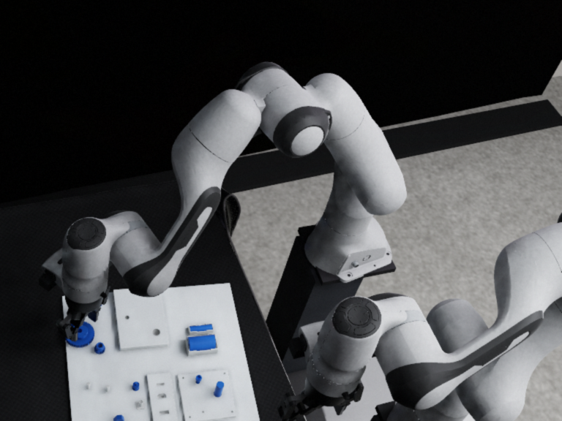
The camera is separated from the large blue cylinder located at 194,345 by 1.81 metres.
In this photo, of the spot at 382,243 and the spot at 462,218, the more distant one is the spot at 462,218.
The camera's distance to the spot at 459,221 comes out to 3.34 metres.
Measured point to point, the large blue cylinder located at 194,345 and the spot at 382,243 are 0.54 metres apart.
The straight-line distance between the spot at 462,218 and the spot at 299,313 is 1.39 metres.
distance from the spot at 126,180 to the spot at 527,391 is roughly 1.62 metres
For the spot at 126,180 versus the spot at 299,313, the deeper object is the spot at 126,180.
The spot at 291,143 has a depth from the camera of 1.51 metres.
